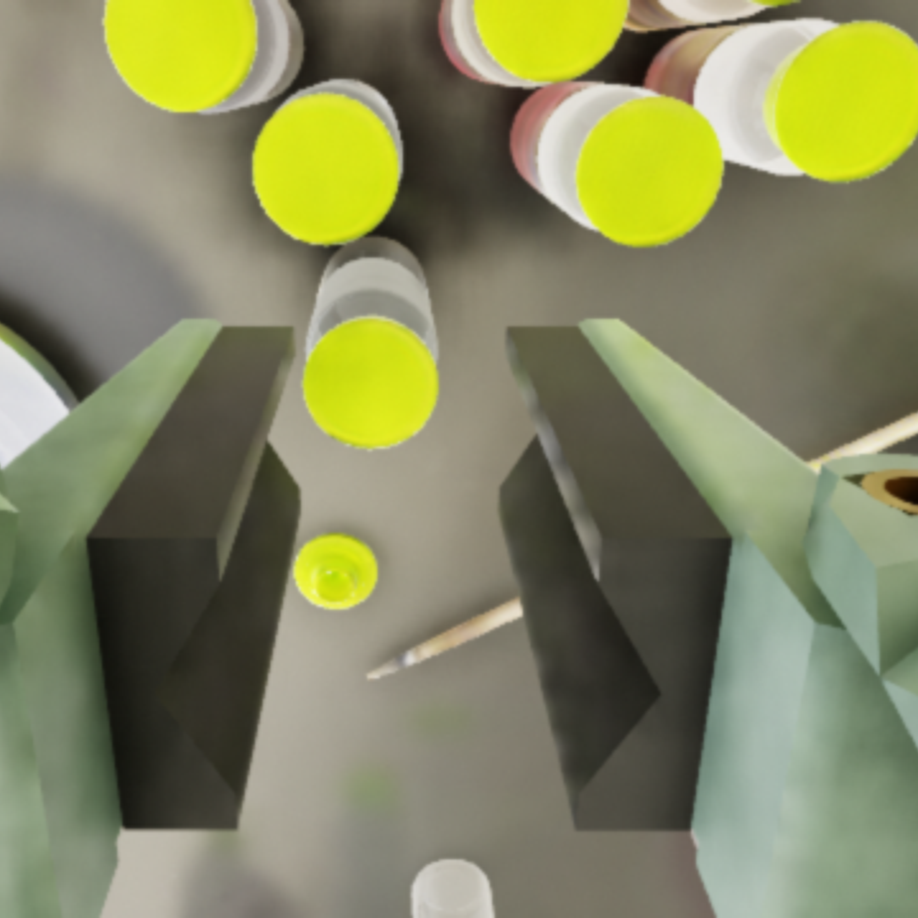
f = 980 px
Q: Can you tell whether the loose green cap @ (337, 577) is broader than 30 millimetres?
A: no
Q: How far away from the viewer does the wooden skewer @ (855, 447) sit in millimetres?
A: 183 millimetres
